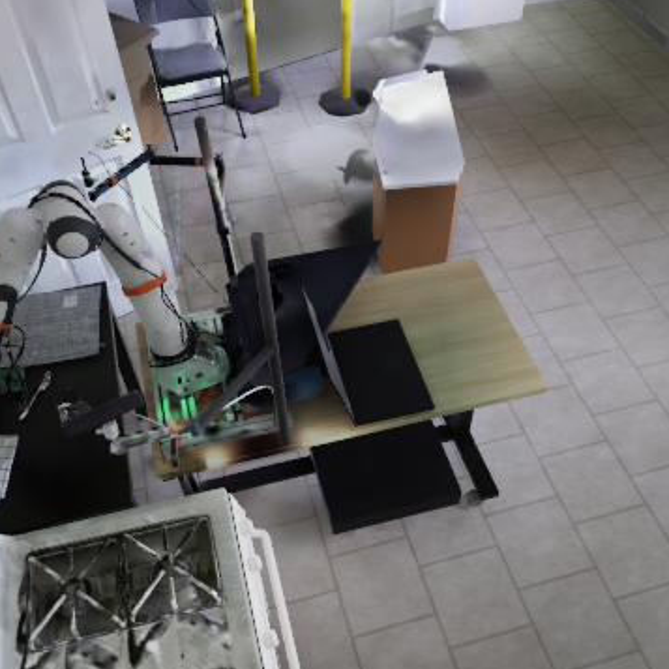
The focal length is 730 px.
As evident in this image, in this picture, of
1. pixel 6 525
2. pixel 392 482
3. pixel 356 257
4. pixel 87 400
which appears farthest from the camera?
pixel 392 482

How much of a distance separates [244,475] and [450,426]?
32.55 inches

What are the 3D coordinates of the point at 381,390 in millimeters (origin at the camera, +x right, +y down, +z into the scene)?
(142, 170, 2190)

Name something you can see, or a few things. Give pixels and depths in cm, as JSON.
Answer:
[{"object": "laptop", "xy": [364, 379], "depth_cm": 222.1}]

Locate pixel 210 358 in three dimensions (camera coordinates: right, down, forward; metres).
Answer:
(-0.365, 0.073, 2.152)

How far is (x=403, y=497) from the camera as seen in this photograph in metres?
2.55

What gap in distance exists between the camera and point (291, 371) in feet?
6.85

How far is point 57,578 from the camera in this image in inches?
63.51

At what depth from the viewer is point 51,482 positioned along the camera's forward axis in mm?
2011

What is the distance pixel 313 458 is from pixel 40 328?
1042 mm

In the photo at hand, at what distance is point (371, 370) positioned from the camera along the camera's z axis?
2.25m

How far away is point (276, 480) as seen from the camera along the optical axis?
8.945 feet

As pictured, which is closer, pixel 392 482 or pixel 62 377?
pixel 62 377

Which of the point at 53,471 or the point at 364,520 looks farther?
the point at 364,520

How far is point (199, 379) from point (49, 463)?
1.582ft

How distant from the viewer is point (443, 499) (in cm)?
256.3

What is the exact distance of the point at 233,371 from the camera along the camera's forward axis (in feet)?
7.21

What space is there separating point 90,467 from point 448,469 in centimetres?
125.4
